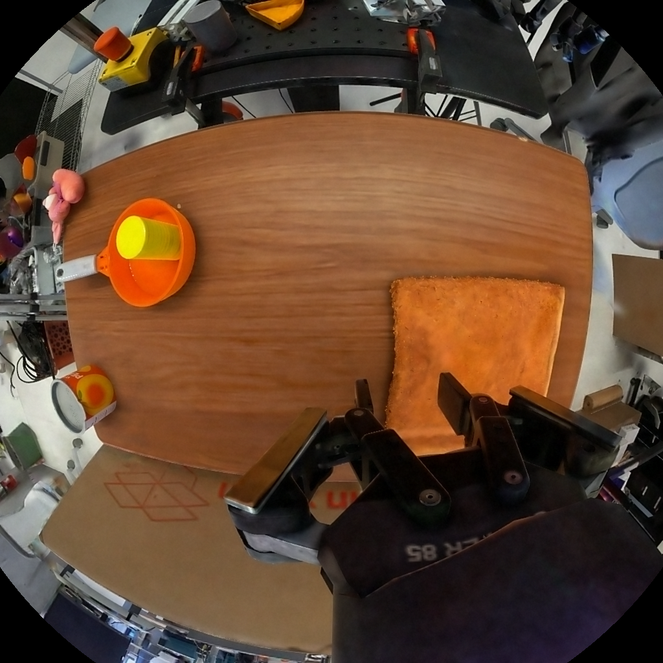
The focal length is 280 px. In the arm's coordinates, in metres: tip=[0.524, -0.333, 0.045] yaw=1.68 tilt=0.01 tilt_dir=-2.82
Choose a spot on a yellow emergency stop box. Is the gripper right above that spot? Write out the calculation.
Yellow emergency stop box: at (147, 72)
Spot straight below the gripper: (387, 356)
Gap right in the picture ≈ -0.245 m
Gap up in the picture ≈ 0.352 m
Picture right, in the arm's axes = (cos(yaw), sin(yaw)) = (cos(1.68), sin(1.68)) = (-0.109, 0.994)
Picture up, in the arm's axes = (-sin(yaw), cos(yaw)) = (-0.994, -0.109)
Move = gap right × picture right + gap up × picture up = -0.245 × (-0.109, 0.994) + 0.352 × (-0.994, -0.109) = (-0.323, -0.282) m
New position = tip + move = (0.524, -0.333) + (-0.323, -0.282) = (0.201, -0.615) m
Length of the move = √((-0.323)² + (-0.282)²) = 0.429 m
Lined up (within 0.02 m)? 0.429 ≥ 0.02, so no
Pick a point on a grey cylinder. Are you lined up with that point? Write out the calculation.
Grey cylinder: at (224, 35)
Spot straight below the gripper: (387, 356)
Gap right in the picture ≈ -0.140 m
Gap up in the picture ≈ 0.361 m
Picture right, in the arm's axes = (cos(yaw), sin(yaw)) = (cos(1.68), sin(1.68)) = (-0.109, 0.994)
Picture up, in the arm's axes = (-sin(yaw), cos(yaw)) = (-0.994, -0.109)
Move = gap right × picture right + gap up × picture up = -0.140 × (-0.109, 0.994) + 0.361 × (-0.994, -0.109) = (-0.344, -0.179) m
New position = tip + move = (0.524, -0.333) + (-0.344, -0.179) = (0.180, -0.512) m
Length of the move = √((-0.344)² + (-0.179)²) = 0.388 m
Lined up (within 0.02 m)? 0.388 ≥ 0.02, so no
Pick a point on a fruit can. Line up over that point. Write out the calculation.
Fruit can: at (67, 397)
Spot straight below the gripper: (387, 356)
Gap right in the picture ≈ -0.328 m
Gap up in the picture ≈ -0.022 m
Picture right, in the arm's axes = (cos(yaw), sin(yaw)) = (cos(1.68), sin(1.68)) = (-0.109, 0.994)
Picture up, in the arm's axes = (-sin(yaw), cos(yaw)) = (-0.994, -0.109)
Move = gap right × picture right + gap up × picture up = -0.328 × (-0.109, 0.994) + (-0.022) × (-0.994, -0.109) = (0.058, -0.324) m
New position = tip + move = (0.524, -0.333) + (0.058, -0.324) = (0.582, -0.657) m
Length of the move = √(0.058² + (-0.324)²) = 0.329 m
Lined up already (within 0.02 m)? 0.329 ≥ 0.02, so no
